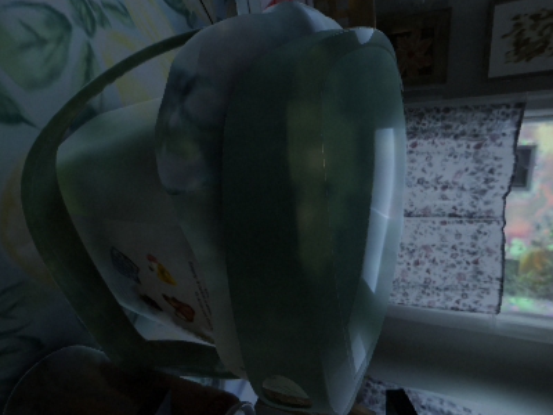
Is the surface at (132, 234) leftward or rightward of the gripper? left
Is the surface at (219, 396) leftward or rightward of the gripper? left
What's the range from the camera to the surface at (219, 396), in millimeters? 148
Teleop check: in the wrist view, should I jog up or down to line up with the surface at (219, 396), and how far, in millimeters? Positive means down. 27
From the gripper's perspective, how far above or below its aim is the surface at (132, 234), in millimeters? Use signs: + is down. -66
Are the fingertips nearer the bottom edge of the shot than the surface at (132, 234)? yes
